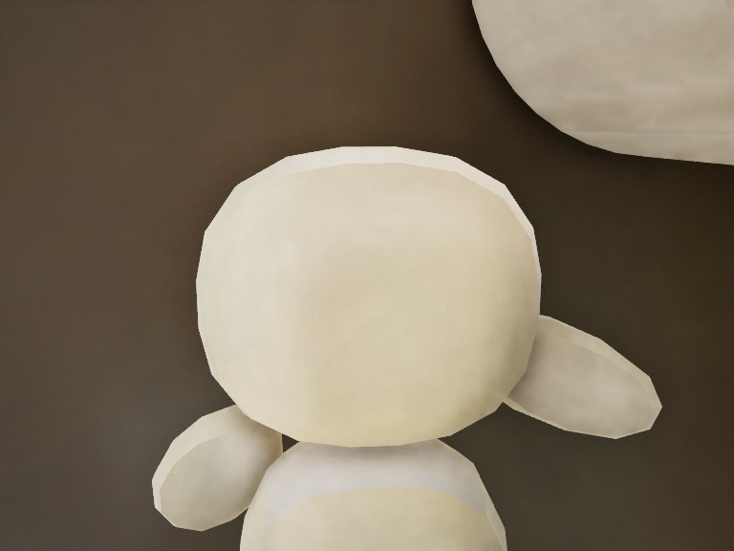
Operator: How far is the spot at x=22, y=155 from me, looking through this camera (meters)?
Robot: approx. 0.151 m
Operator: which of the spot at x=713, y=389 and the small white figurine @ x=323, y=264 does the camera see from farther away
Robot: the spot at x=713, y=389
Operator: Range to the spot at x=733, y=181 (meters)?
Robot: approx. 0.161 m
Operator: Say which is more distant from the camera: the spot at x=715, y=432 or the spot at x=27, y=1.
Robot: the spot at x=715, y=432
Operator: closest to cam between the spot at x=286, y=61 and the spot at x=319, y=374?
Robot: the spot at x=319, y=374
